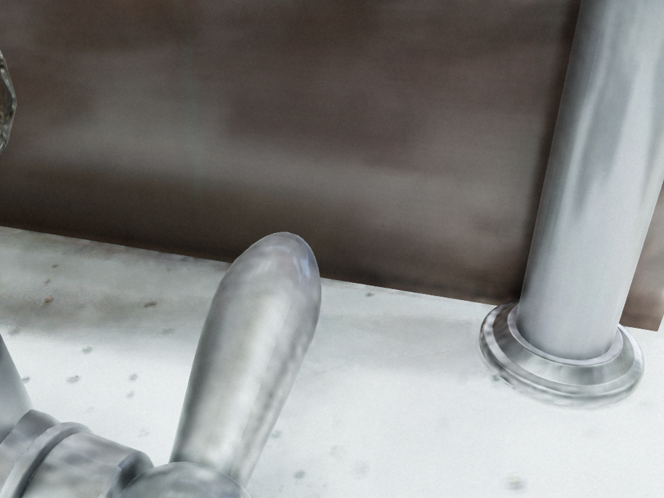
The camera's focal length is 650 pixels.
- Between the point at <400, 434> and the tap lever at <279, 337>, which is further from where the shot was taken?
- the point at <400, 434>
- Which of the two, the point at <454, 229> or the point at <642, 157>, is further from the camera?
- the point at <454, 229>
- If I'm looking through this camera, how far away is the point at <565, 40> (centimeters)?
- 16.9 cm
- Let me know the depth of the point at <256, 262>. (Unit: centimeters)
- 12.3 cm
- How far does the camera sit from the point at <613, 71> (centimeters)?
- 14.2 cm
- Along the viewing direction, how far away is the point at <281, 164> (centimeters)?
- 20.8 cm
